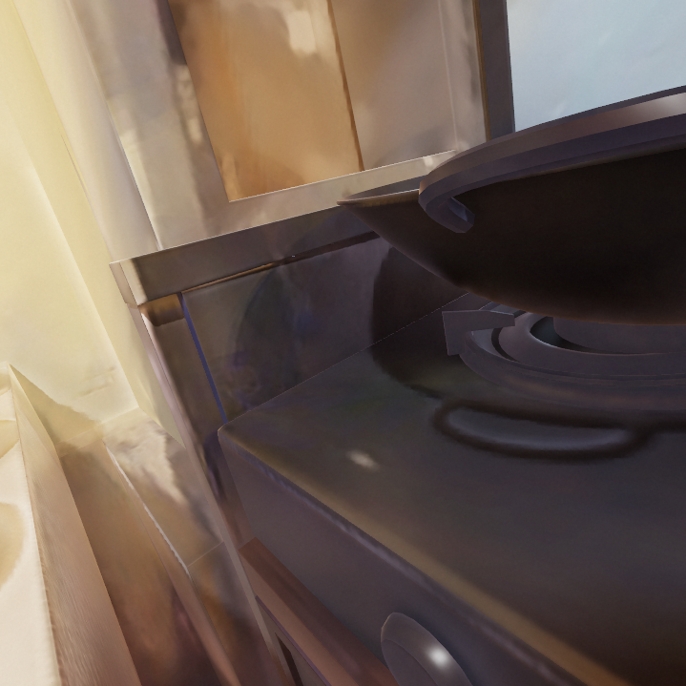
Which is nearest the camera out of the pot support @ <462, 325> and the black wok @ <565, 191>? Answer: Should be the black wok.
The point at <679, 248> is how far from the camera? Answer: That's 109 mm.
How far into the scene is the point at <257, 443>, counting from the camera? Answer: Looks like 228 mm.
camera to the point at <606, 616> distance pls Answer: Approximately 106 mm.
